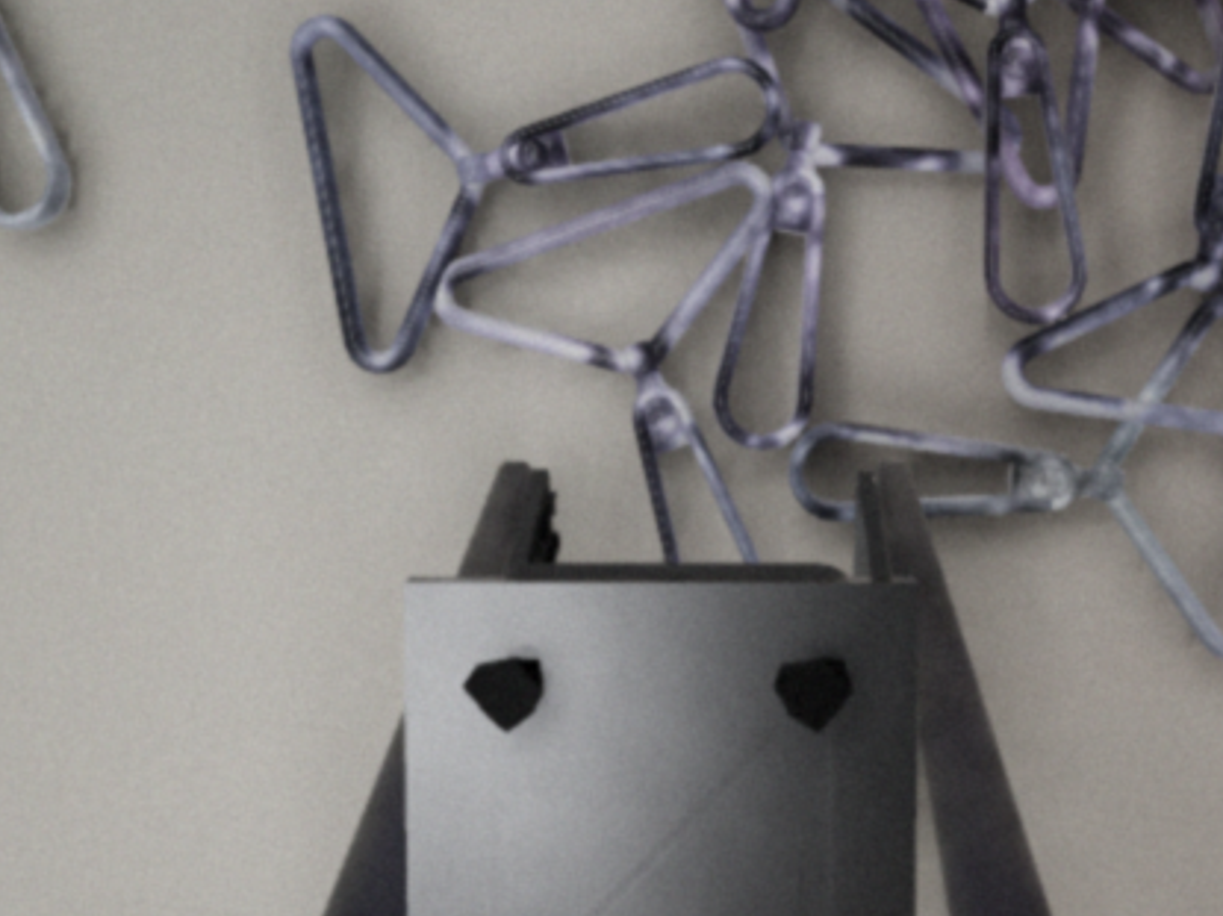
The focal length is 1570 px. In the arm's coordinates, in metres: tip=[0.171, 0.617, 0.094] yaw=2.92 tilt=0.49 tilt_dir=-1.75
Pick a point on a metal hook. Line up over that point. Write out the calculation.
Metal hook: pixel (661, 425)
Where the gripper would land: (709, 544)
Gap right in the picture ~ -0.007 m
Gap up in the picture ~ 0.016 m
Picture right, in the arm's axes = (cos(yaw), sin(yaw)) = (cos(2.92), sin(2.92)) = (-0.976, 0.220)
Picture up, in the arm's axes = (-sin(yaw), cos(yaw)) = (-0.220, -0.976)
Move = gap right * picture right + gap up * picture up = -0.007 * (-0.976, 0.220) + 0.016 * (-0.220, -0.976) = (0.003, -0.017) m
New position = tip + move = (0.171, 0.617) + (0.003, -0.017) = (0.174, 0.600) m
Length of the move = sqrt(0.003**2 + (-0.017)**2) = 0.017 m
Already lined up (within 0.02 m)? 0.017 < 0.02, so yes
